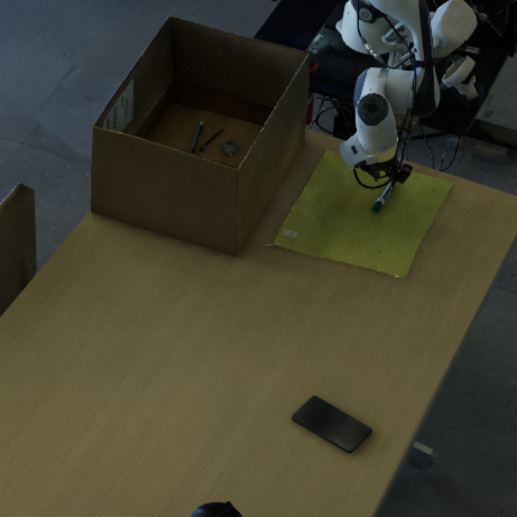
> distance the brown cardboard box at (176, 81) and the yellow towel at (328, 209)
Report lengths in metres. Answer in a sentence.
I get 0.5 m.
